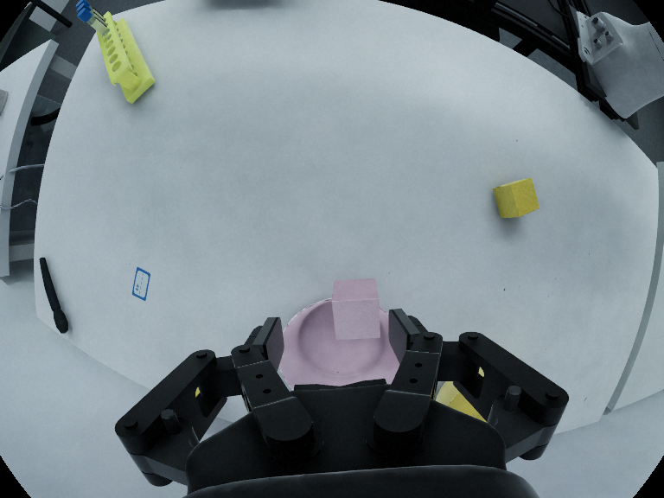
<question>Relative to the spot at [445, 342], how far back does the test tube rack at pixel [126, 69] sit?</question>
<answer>roughly 0.096 metres</answer>
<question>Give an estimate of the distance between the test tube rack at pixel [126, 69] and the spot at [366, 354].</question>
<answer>roughly 0.439 metres</answer>
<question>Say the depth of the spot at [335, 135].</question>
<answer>roughly 0.260 metres</answer>
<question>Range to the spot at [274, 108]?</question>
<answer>roughly 0.257 metres</answer>
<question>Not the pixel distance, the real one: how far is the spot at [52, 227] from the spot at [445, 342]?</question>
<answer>roughly 0.536 metres</answer>
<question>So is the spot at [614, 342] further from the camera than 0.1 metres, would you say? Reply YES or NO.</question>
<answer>YES</answer>
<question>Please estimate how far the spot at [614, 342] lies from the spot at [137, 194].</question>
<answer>roughly 0.807 metres</answer>
